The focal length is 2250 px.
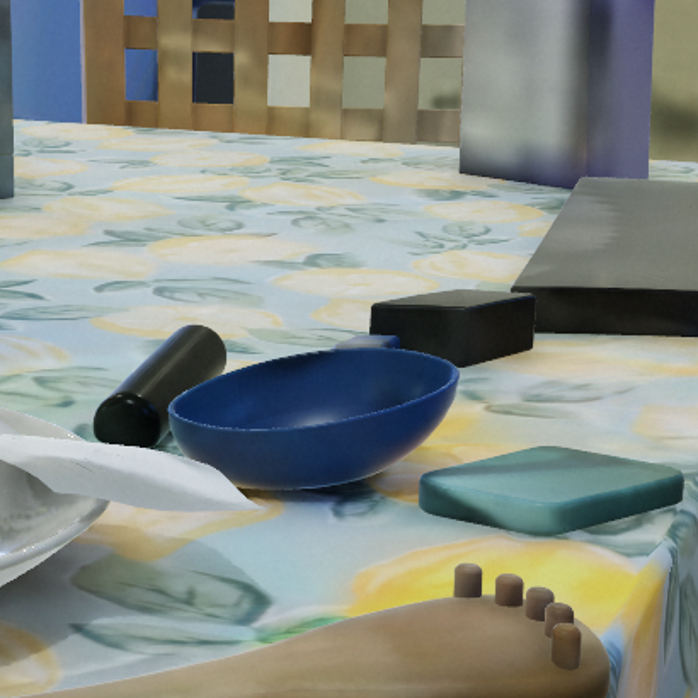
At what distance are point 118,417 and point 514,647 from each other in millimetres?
250

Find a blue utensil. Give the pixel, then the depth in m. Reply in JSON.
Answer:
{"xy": [310, 434], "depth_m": 0.693}

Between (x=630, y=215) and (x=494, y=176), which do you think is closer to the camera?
(x=630, y=215)

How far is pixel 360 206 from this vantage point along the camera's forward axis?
4.170ft

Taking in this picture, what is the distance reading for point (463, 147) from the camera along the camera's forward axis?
1.400m

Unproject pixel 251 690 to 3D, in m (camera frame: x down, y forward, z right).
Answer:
(0.079, 0.517, -0.023)

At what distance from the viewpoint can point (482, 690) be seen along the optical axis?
52.3 centimetres

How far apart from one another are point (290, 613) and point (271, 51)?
119.5cm

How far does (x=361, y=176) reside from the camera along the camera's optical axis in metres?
1.386

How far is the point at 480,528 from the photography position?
0.682 metres

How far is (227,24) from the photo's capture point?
175.5 cm

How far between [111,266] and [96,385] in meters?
0.239

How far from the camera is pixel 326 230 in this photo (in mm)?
1191

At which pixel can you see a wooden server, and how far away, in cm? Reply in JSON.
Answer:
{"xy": [363, 654], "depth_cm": 53.2}

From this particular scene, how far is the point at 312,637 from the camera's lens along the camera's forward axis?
543 millimetres

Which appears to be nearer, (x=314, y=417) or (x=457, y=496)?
(x=457, y=496)

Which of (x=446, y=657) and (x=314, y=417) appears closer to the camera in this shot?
(x=446, y=657)

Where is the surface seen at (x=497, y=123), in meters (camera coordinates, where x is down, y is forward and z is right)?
(-0.138, 1.381, 0.091)

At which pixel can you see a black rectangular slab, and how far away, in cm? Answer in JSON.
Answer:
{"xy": [630, 269], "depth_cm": 100.0}

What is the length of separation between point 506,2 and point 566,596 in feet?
2.598
